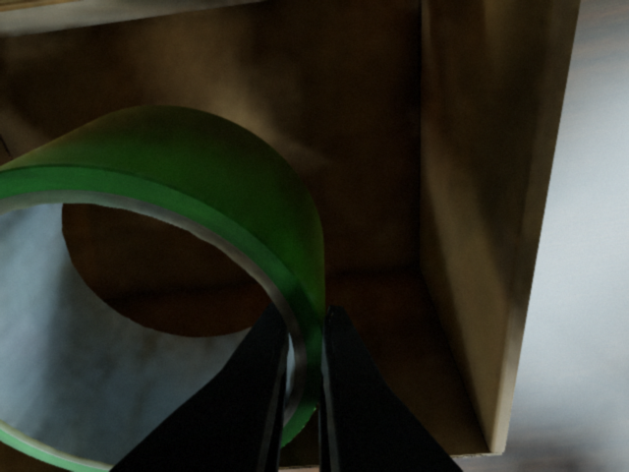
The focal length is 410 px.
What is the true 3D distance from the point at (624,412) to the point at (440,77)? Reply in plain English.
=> About 268 mm, straight-line.
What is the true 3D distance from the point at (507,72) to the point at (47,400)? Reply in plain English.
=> About 138 mm, straight-line.
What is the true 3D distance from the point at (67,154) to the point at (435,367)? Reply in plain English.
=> About 139 mm, straight-line.
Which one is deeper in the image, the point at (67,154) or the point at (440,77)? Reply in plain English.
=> The point at (440,77) sits farther back.
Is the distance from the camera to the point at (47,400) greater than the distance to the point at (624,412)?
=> No
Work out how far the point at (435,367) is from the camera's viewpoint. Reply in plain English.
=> It's about 157 mm away.
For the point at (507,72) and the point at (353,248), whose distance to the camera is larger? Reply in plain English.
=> The point at (353,248) is further away.
